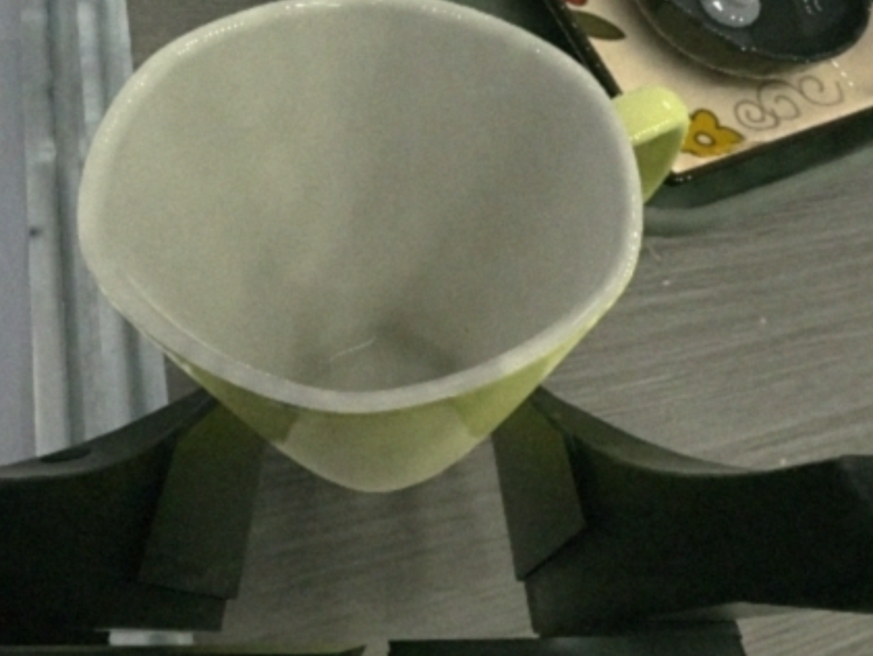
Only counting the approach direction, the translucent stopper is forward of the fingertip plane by 0.244m.
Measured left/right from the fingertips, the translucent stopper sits 0.207m right.
